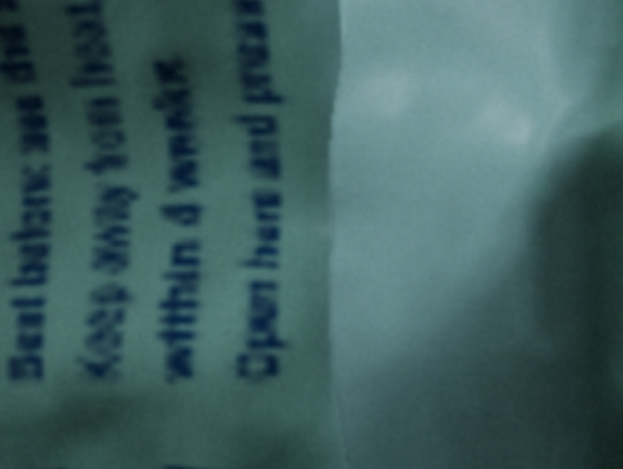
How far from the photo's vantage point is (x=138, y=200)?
2.26 inches

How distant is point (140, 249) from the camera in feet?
0.19

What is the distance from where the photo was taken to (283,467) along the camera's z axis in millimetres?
57

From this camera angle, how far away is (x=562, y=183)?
46 millimetres

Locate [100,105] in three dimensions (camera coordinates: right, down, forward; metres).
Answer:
(-0.007, -0.004, 0.057)

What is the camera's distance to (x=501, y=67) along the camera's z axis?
0.155 feet

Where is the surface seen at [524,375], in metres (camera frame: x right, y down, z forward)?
(0.006, 0.004, 0.049)

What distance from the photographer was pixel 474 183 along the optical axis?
47 mm

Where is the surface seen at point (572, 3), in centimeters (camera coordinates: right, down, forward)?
(0.7, -0.7, 4.7)

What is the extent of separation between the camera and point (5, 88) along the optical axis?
5.8 centimetres

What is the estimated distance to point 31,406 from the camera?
0.194 feet

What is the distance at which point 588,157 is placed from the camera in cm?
4.6
